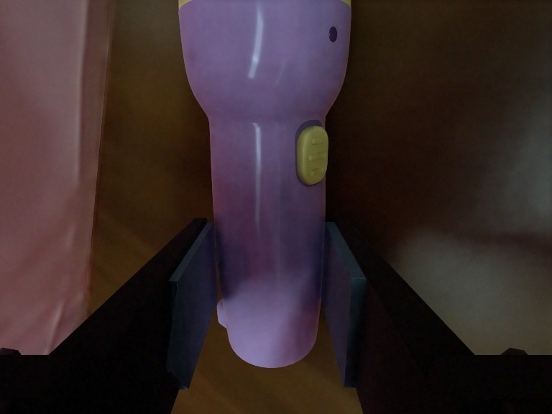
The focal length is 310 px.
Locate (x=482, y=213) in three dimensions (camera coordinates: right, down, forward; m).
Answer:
(0.066, 0.002, 0.098)

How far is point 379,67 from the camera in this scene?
102 millimetres

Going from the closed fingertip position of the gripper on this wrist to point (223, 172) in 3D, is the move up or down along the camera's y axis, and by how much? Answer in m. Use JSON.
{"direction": "up", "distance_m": 0.028}

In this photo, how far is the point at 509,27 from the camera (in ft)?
0.276

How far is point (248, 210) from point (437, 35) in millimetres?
77

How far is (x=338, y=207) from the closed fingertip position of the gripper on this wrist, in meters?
0.036

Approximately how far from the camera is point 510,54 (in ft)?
0.280

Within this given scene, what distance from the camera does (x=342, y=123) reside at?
0.112 meters

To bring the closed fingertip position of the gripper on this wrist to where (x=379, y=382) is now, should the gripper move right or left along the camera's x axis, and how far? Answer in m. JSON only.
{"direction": "right", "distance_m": 0.021}

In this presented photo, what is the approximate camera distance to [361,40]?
0.335 feet

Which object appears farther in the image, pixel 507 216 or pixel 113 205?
pixel 113 205

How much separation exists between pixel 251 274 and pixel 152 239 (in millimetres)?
112

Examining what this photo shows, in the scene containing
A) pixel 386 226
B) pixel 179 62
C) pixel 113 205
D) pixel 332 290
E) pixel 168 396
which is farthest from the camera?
pixel 113 205

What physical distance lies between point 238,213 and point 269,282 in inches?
0.90

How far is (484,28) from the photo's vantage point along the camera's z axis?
0.284 ft

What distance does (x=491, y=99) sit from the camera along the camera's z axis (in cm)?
9.0

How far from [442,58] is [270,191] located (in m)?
0.067

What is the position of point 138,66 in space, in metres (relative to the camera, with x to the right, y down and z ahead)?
(-0.068, -0.070, 0.152)

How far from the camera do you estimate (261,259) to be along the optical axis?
0.087 meters

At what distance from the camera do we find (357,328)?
0.218 ft

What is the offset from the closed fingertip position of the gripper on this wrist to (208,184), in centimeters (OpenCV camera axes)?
(-3.1, -2.9, 4.6)

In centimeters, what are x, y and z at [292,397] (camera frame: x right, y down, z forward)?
(0.9, 9.8, 15.8)

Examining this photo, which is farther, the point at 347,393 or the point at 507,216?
the point at 347,393

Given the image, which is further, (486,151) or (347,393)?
(347,393)

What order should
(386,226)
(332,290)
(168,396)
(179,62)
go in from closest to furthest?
(168,396)
(332,290)
(386,226)
(179,62)

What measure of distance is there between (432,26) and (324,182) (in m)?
0.057

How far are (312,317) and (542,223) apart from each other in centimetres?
7.5
